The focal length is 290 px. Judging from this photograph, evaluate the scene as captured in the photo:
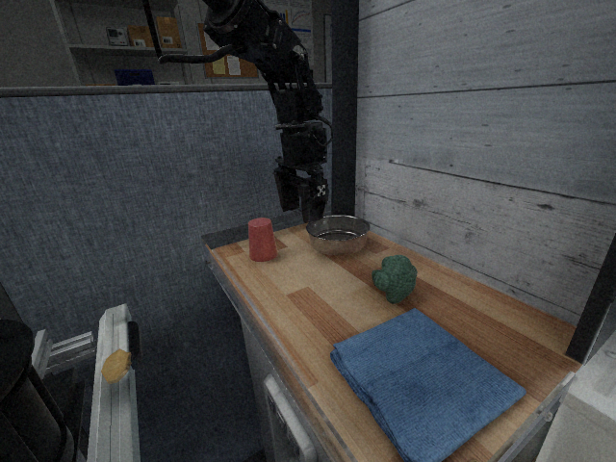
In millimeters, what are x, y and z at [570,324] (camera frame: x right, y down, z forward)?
(247, 89, 273)

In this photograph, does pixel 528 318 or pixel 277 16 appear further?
pixel 528 318

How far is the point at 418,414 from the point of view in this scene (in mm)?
194

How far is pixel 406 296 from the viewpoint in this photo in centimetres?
32.3

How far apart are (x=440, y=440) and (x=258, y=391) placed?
373 mm

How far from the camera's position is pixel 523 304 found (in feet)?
0.991

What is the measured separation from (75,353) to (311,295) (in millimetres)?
260

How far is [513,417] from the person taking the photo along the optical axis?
0.649 feet

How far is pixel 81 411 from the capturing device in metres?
0.212

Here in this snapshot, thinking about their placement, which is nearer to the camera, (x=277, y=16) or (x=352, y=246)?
(x=277, y=16)

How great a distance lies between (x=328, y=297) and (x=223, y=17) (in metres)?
0.278

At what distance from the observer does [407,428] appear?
18.6 cm

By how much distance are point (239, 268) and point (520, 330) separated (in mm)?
323

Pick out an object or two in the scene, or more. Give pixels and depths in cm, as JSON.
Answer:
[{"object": "blue napkin", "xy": [449, 404], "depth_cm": 20.0}, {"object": "red cup", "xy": [256, 229], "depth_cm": 39.5}, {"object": "green toy broccoli", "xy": [403, 282], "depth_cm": 29.9}, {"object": "silver metal pan", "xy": [342, 235], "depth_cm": 47.6}]

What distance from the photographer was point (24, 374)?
0.151 metres

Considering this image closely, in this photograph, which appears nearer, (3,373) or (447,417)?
(3,373)

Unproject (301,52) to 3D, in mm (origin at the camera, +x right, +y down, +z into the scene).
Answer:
(-6, -174, 282)

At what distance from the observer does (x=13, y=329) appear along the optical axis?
0.167 m
